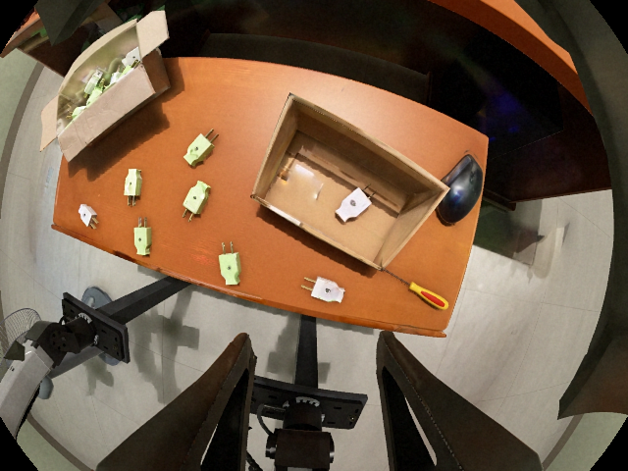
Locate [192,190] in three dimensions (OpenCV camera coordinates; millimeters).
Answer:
(-176, -65, 330)

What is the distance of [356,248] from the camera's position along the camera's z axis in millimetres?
340

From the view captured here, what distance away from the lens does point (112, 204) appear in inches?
13.63

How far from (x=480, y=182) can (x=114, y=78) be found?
0.643 m

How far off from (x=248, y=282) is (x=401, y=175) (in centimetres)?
25.8

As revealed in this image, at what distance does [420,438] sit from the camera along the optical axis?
0.065 meters

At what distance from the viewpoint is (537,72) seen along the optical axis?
381 millimetres

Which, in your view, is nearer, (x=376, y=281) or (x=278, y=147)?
(x=278, y=147)

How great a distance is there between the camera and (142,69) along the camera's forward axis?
0.781 feet

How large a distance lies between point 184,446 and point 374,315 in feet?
1.178

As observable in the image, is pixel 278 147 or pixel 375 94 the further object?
pixel 375 94

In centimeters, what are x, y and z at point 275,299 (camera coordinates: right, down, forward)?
(-5.8, 9.6, 36.1)

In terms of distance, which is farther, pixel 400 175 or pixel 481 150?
pixel 481 150

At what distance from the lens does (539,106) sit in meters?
0.382

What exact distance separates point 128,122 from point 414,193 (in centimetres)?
49.7

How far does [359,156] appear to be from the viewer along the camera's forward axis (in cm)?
29.8

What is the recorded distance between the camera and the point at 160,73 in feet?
0.975
